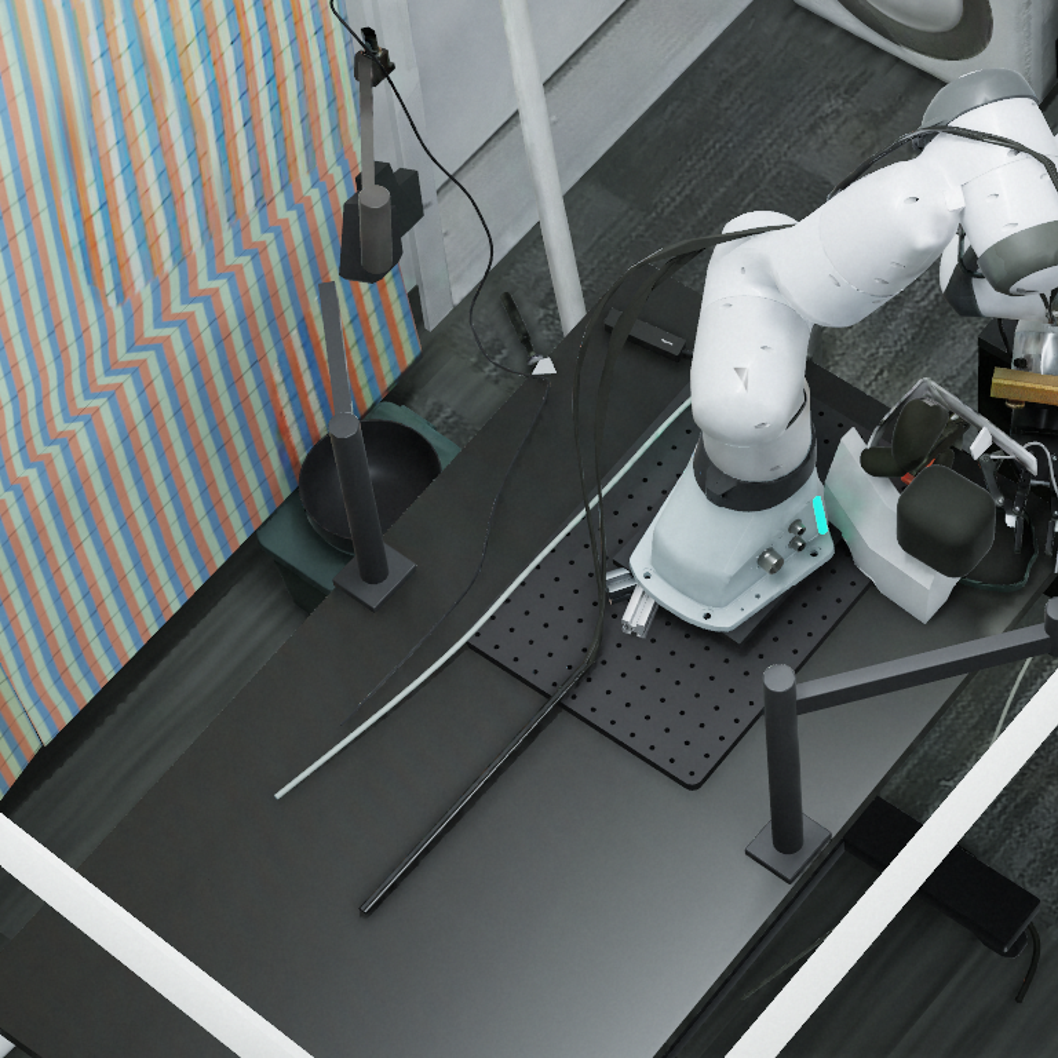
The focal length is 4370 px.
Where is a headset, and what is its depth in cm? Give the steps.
Location: (942, 532)
Edge pixels: (845, 435), (989, 549)
Size in the image = sqrt((989 - 845)^2 + (549 - 435)^2) = 184 px
Real size: about 19.3 cm
Distance from the camera = focal length * real size / size in the image = 4370 * 19.3 / 184 = 458.4 cm
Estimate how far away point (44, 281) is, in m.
4.829
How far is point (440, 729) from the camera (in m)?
4.500
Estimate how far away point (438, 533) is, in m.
4.626
